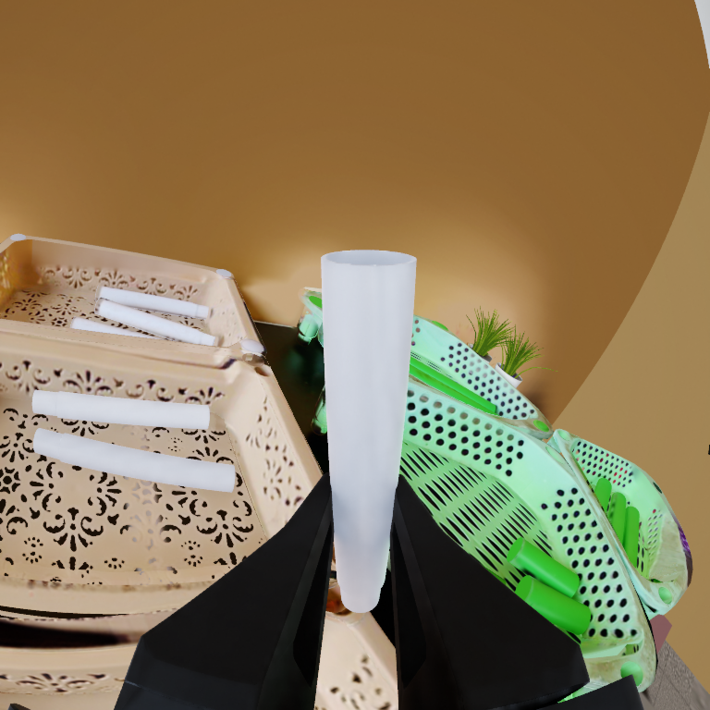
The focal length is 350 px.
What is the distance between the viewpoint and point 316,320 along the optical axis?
1.445 ft

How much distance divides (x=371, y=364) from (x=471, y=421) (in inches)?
12.75

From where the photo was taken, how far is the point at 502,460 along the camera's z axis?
366mm

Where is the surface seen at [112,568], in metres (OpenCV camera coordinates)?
(-0.128, 0.113, 0.130)

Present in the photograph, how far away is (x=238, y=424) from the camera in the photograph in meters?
0.255

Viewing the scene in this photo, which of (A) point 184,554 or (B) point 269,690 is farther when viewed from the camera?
(A) point 184,554

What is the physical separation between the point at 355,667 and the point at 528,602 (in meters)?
0.169

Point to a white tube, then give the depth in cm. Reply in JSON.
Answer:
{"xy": [350, 286], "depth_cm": 6.1}

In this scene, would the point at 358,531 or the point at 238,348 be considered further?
the point at 238,348

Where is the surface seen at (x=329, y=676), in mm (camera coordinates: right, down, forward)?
(-12, 152, 116)

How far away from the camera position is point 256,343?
294 millimetres

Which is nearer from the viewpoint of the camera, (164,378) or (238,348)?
(164,378)

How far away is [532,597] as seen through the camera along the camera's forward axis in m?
0.201

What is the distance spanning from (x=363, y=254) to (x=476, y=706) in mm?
82

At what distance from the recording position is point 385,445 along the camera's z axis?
0.253ft

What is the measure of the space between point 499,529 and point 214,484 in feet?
0.856

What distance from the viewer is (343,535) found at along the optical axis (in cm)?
9.4

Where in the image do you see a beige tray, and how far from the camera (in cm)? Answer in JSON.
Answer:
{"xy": [236, 399], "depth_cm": 26.8}

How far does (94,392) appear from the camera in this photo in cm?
20.9
